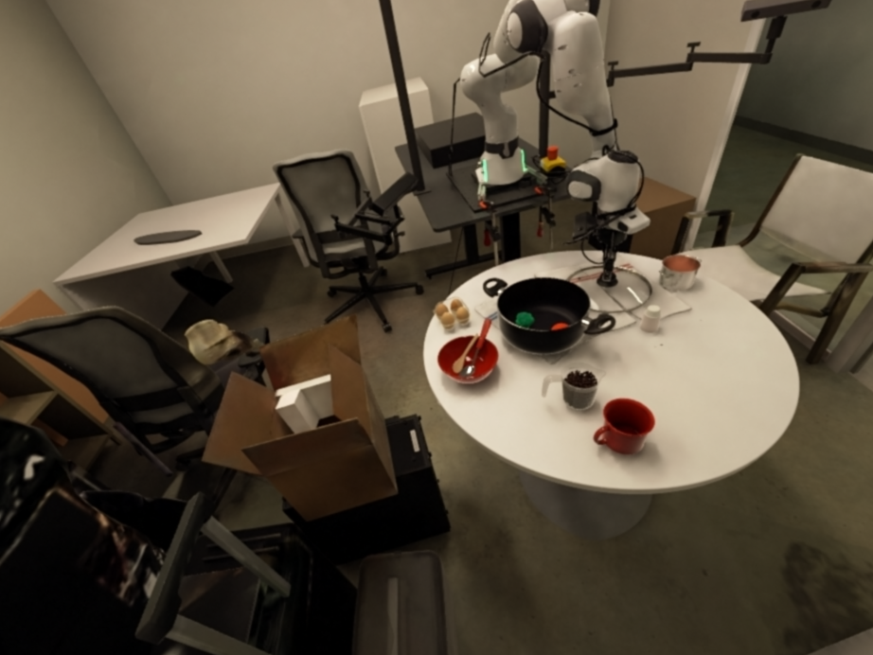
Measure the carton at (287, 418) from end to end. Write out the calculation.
True size: about 48.8 cm
Endpoints: (267, 343), (314, 519)
Apparent size = sqrt((314 - 267)^2 + (519 - 343)^2) = 182 px
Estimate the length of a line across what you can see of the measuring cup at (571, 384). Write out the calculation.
True size: about 10.1 cm
Endpoints: (564, 403), (580, 362)
Apparent size = sqrt((580 - 564)^2 + (403 - 362)^2) = 44 px
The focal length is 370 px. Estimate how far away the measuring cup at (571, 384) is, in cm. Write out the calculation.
Depth = focal length * true size / apparent size = 370 * 10.1 / 44 = 84.9 cm
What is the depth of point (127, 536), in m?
1.159
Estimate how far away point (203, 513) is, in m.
0.598
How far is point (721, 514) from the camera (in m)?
1.259
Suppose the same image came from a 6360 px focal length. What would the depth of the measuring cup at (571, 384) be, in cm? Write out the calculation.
Depth = focal length * true size / apparent size = 6360 * 10.1 / 44 = 1459.9 cm
